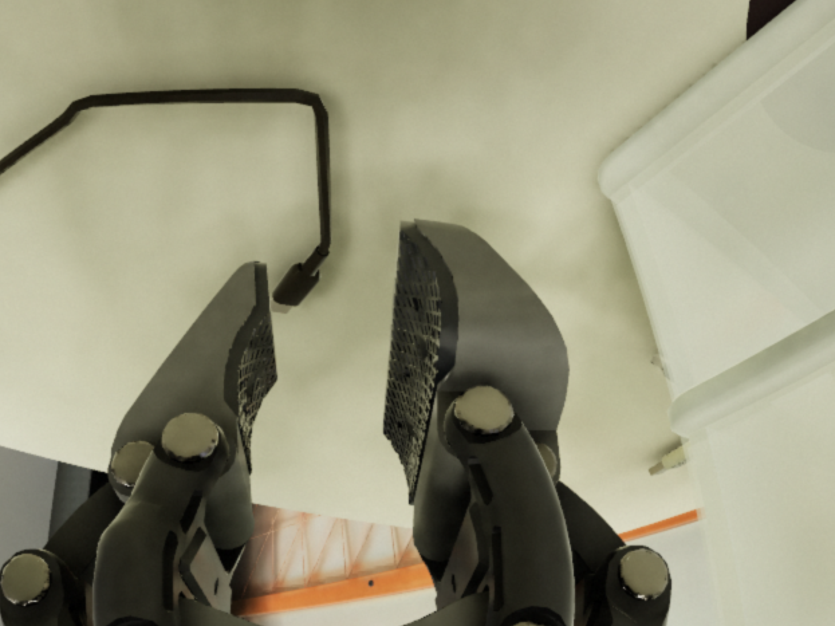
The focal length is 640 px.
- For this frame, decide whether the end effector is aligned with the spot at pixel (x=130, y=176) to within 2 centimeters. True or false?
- false
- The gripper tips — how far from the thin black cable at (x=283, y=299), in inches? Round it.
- 2 inches
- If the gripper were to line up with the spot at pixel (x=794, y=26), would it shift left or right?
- right
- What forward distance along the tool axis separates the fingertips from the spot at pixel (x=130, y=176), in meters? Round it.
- 0.03 meters
